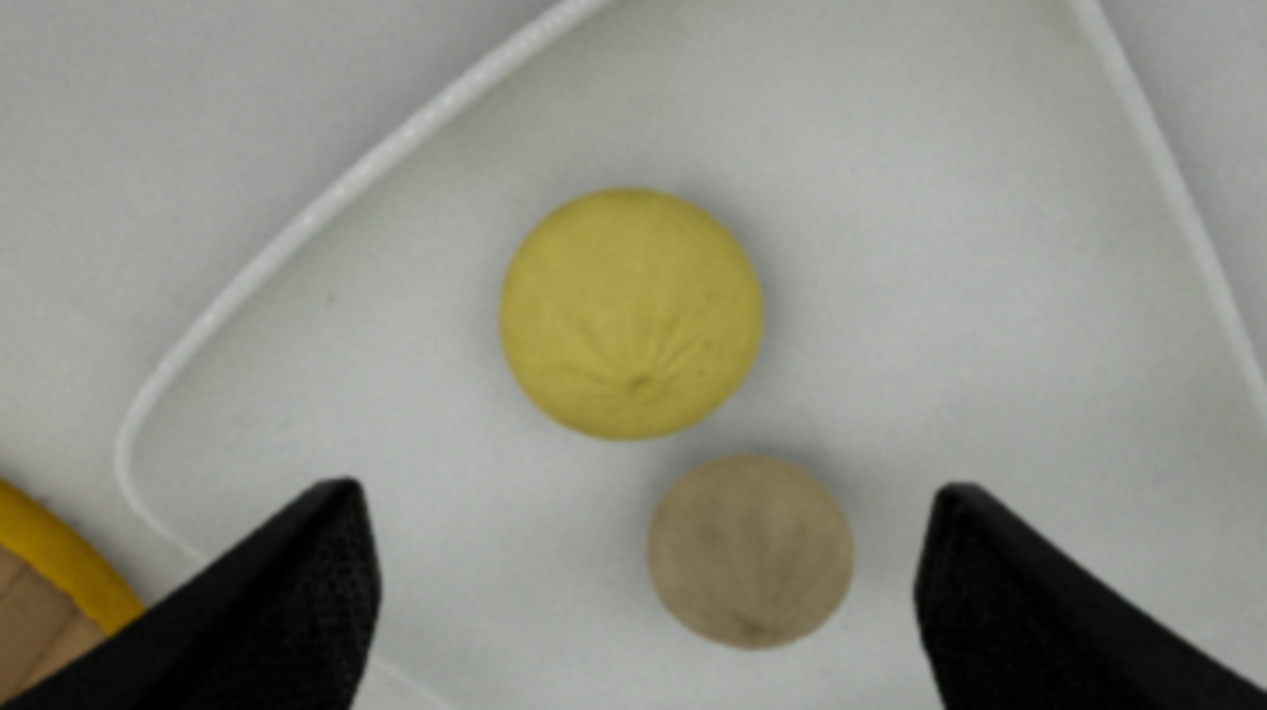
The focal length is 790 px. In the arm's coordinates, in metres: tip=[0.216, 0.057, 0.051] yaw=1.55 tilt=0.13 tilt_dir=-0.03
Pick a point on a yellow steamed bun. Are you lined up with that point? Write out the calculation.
Yellow steamed bun: at (642, 327)
Where the gripper would land: (647, 371)
Gap right in the picture ≈ -0.001 m
Gap up in the picture ≈ 0.009 m
Picture right, in the arm's axes = (cos(yaw), sin(yaw)) = (cos(1.55), sin(1.55)) = (0.021, 1.000)
Picture up, in the arm's axes = (-sin(yaw), cos(yaw)) = (-1.000, 0.021)
Move = gap right * picture right + gap up * picture up = -0.001 * (0.021, 1.000) + 0.009 * (-1.000, 0.021) = (-0.009, -0.001) m
Target = tip + move = (0.216, 0.057) + (-0.009, -0.001) = (0.207, 0.056) m
Length of the move = sqrt((-0.009)^2 + (-0.001)^2) = 0.009 m
Lined up (within 0.02 m)? 0.009 < 0.02, so yes
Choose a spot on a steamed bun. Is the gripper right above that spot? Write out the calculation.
Steamed bun: at (747, 592)
Where the gripper would land: (647, 371)
Gap right in the picture ≈ 0.022 m
Gap up in the picture ≈ -0.061 m
Picture right, in the arm's axes = (cos(yaw), sin(yaw)) = (cos(1.55), sin(1.55)) = (0.021, 1.000)
Picture up, in the arm's axes = (-sin(yaw), cos(yaw)) = (-1.000, 0.021)
Move = gap right * picture right + gap up * picture up = 0.022 * (0.021, 1.000) + (-0.061) * (-1.000, 0.021) = (0.061, 0.021) m
Target = tip + move = (0.216, 0.057) + (0.061, 0.021) = (0.277, 0.078) m
Length of the move = sqrt(0.061^2 + 0.021^2) = 0.065 m
Lined up (within 0.02 m)? 0.065 >= 0.02, so no
